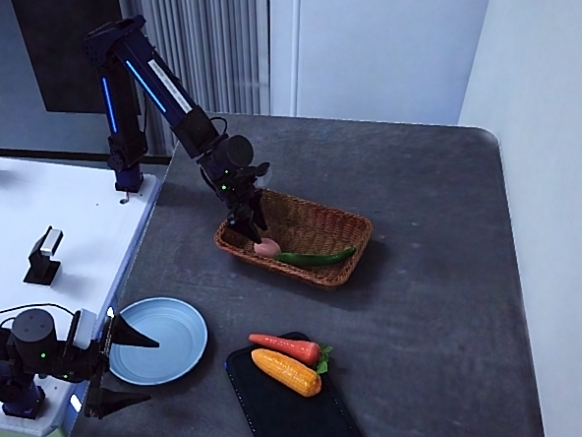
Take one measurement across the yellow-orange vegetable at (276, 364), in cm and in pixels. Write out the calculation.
Physical span ≈ 13.8 cm
Edge pixels: (253, 350), (320, 390)
Apparent span = √((320 - 253)² + (390 - 350)²) = 78 px
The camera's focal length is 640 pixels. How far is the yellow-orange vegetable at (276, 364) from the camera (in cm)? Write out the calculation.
Depth = focal length × physical span / apparent span = 640 × 13.8 / 78 = 113.2 cm
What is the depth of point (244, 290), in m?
1.288
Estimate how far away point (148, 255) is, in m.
1.379
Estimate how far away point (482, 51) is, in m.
1.920
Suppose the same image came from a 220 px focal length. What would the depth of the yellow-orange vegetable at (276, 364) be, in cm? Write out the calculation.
Depth = focal length × physical span / apparent span = 220 × 13.8 / 78 = 38.9 cm
